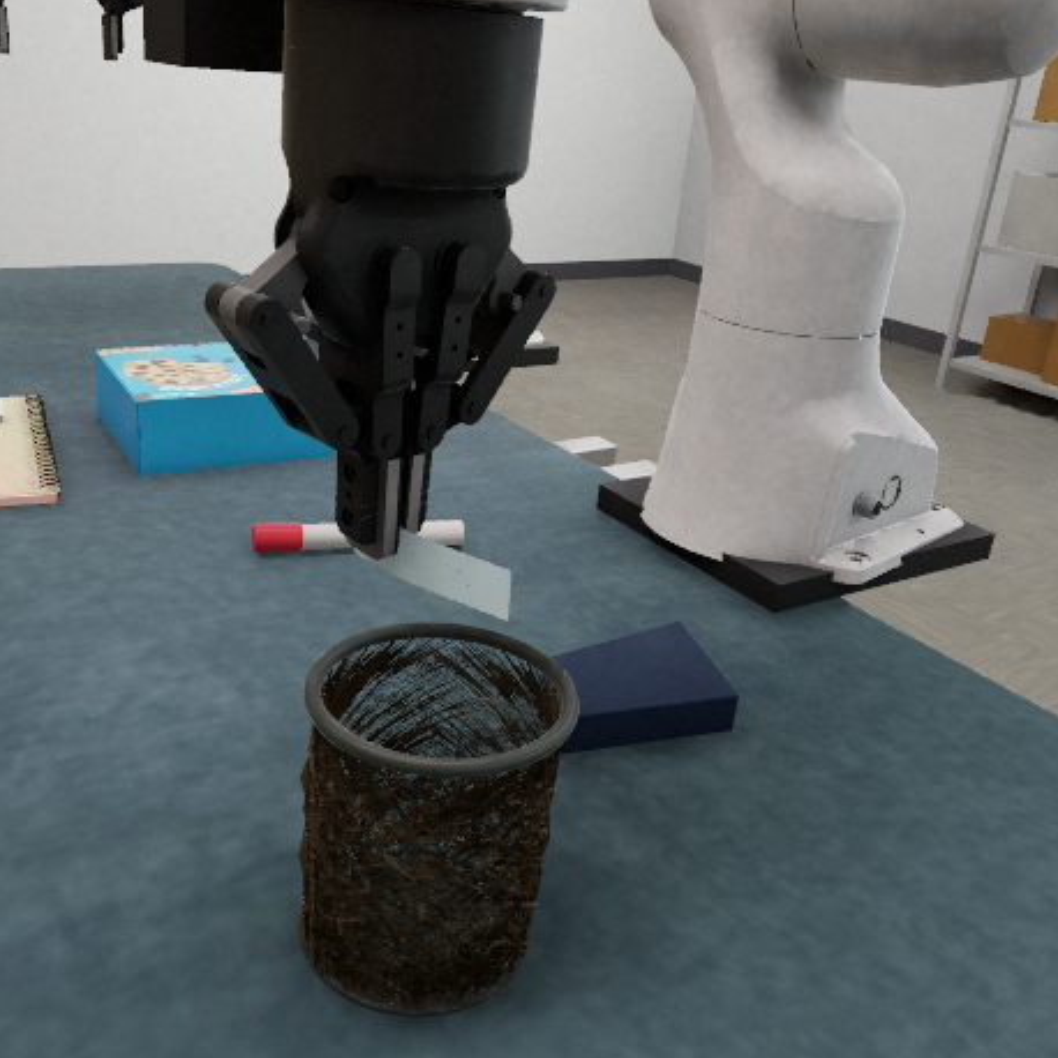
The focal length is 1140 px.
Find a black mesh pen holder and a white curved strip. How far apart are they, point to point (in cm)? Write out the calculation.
Black mesh pen holder: pixel (416, 915), depth ≈ 35.5 cm
White curved strip: pixel (477, 574), depth ≈ 36.9 cm
Difference in the image plane ≈ 10.7 cm
Depth difference = 36.9 − 35.5 = 1.4 cm
Total distance = √(difference in the image plane² + depth difference²) = √(10.7² + 1.4²) = 10.8 cm
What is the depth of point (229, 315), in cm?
32.1
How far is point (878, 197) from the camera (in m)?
0.632
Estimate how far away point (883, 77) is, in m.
0.610
